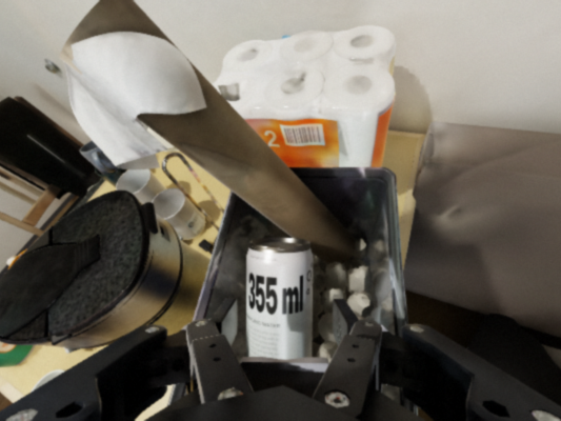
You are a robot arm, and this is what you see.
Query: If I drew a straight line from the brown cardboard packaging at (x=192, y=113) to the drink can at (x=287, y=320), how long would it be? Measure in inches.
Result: 6.3
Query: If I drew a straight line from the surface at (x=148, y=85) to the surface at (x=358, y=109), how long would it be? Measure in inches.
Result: 11.8
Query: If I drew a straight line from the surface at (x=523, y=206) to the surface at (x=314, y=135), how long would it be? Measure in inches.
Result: 17.8
